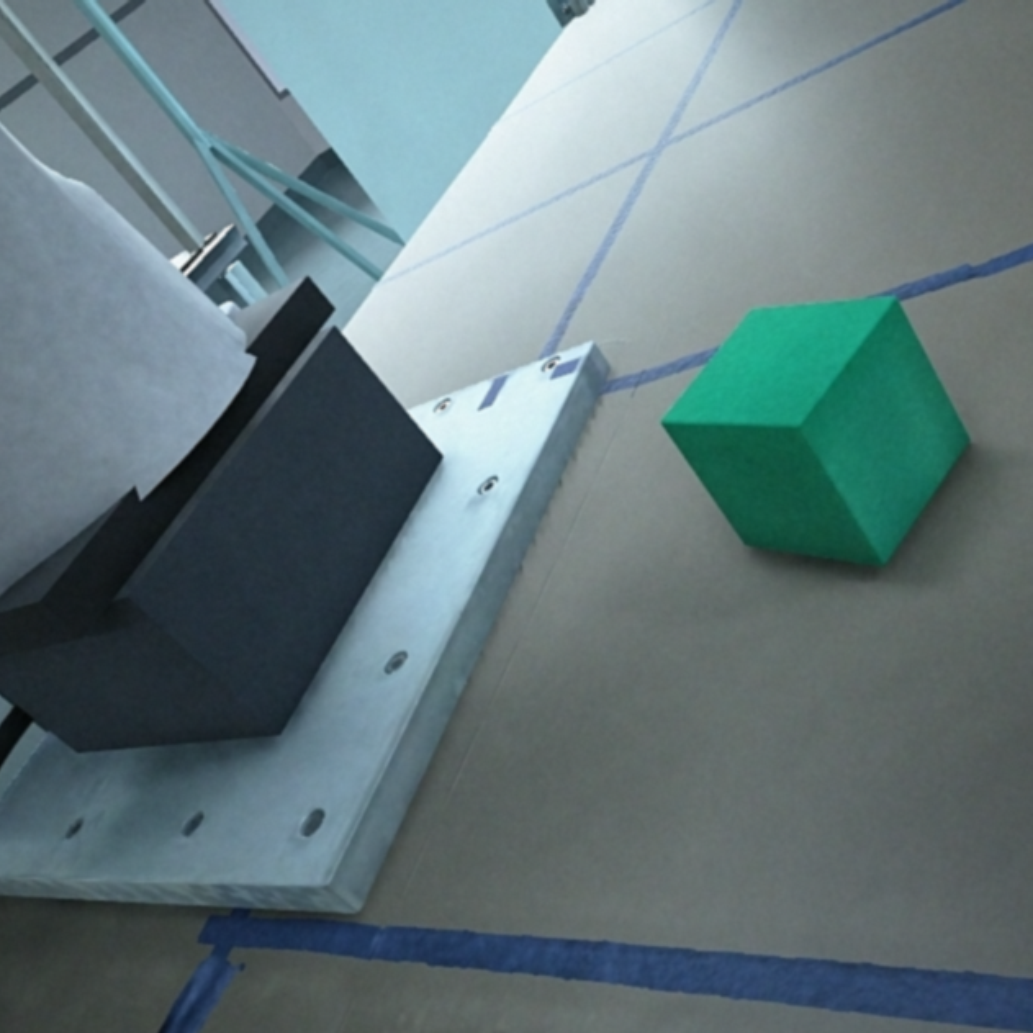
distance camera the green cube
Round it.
0.27 metres
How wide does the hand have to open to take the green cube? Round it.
0.07 metres
